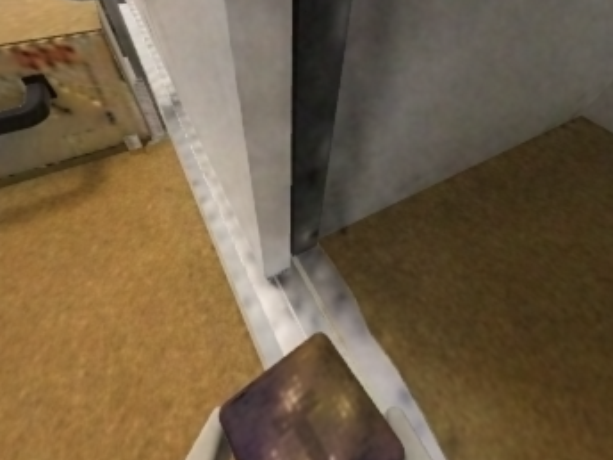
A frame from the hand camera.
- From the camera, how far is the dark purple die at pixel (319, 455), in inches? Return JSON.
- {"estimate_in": 3.2}
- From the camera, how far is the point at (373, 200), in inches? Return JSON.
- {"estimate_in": 7.3}
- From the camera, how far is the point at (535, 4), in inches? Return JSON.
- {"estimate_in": 4.5}
